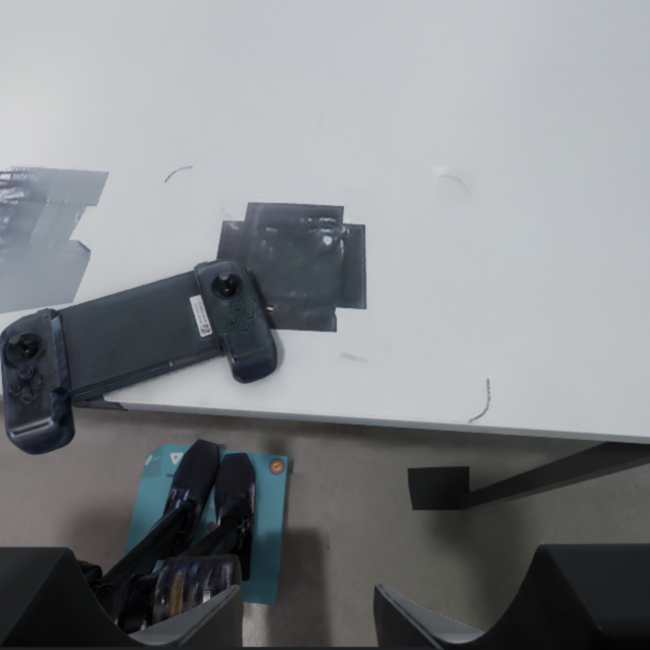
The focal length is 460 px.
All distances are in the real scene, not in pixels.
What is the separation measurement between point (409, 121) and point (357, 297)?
10.28 inches

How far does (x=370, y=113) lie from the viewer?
567 millimetres

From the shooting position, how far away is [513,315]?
0.440 m

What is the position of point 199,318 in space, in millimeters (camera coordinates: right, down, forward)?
(-113, -5, 407)

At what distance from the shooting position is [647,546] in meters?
0.050

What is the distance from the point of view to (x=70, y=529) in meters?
1.009

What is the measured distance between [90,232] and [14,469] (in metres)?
0.896

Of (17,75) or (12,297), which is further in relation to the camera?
(17,75)

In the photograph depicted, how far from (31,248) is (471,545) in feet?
3.380

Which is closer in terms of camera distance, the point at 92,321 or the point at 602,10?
the point at 92,321

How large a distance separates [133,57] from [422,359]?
0.553 meters

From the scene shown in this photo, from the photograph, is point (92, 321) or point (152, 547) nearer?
point (92, 321)

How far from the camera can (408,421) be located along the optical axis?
389 mm

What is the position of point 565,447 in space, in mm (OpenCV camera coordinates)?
(591, 302, 1154)

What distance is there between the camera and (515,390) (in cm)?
40.4

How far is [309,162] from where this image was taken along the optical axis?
20.63 inches

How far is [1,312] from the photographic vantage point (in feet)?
1.366

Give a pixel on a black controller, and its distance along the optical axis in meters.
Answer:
[130,322], 0.402 meters
